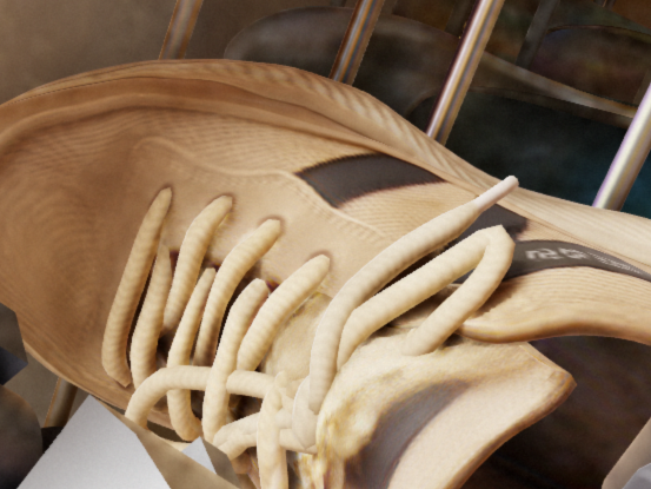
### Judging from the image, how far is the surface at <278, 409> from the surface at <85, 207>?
88 mm

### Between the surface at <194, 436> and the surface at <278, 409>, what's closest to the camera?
the surface at <278, 409>

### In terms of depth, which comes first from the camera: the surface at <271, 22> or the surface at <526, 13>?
the surface at <271, 22>

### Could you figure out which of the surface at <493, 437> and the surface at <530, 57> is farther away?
the surface at <530, 57>

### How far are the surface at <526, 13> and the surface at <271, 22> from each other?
197 mm

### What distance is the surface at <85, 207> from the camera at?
235 mm

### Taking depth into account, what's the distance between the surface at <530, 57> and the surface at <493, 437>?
286 mm

